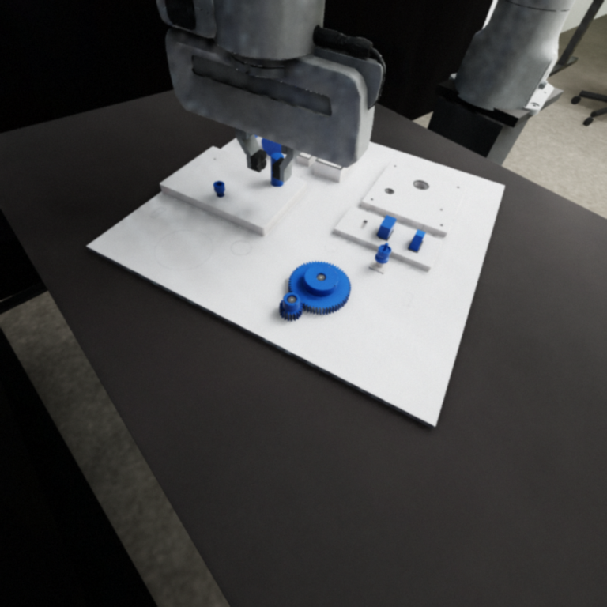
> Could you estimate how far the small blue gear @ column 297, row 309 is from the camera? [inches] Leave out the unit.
12.2
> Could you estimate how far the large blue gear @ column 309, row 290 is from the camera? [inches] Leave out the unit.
12.7
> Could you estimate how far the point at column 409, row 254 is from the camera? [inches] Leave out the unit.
14.5
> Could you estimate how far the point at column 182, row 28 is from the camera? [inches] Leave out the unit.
10.6
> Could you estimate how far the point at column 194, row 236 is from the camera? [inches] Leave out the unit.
14.8
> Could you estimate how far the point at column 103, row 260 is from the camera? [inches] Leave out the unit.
14.0
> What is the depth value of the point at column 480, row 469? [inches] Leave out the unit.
10.0
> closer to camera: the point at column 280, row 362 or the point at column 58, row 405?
point at column 280, row 362
